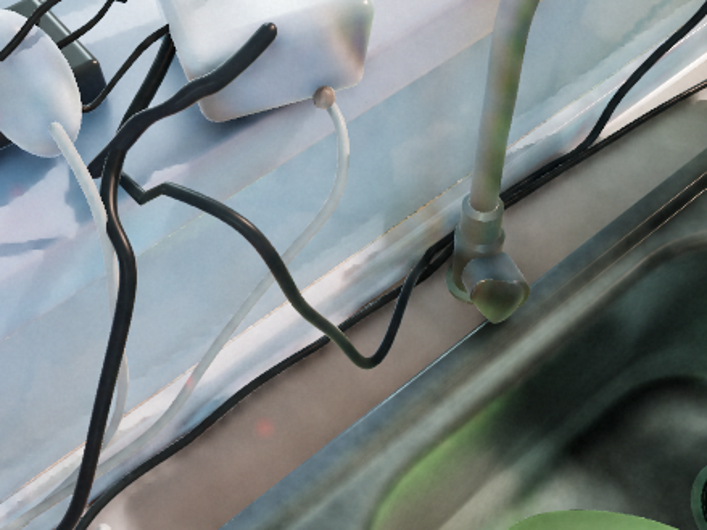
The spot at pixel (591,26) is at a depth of 68.5 cm.
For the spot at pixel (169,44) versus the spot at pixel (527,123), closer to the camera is the spot at pixel (169,44).
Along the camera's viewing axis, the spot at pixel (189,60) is 40.1 cm out.
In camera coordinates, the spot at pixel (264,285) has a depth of 44.8 cm.
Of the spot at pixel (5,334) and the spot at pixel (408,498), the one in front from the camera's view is the spot at pixel (5,334).
